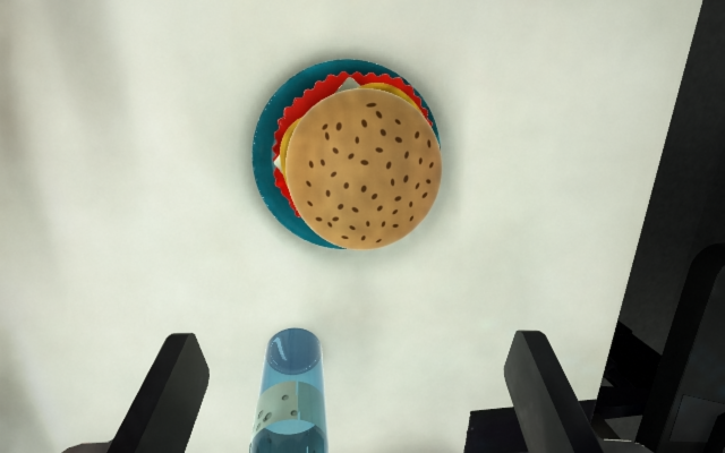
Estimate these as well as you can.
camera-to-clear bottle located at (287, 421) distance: 17 centimeters
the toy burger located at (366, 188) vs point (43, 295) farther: point (43, 295)
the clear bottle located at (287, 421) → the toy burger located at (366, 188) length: 11 centimeters
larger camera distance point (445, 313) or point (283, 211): point (445, 313)
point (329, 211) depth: 15 centimeters
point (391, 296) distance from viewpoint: 24 centimeters
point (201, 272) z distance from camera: 22 centimeters
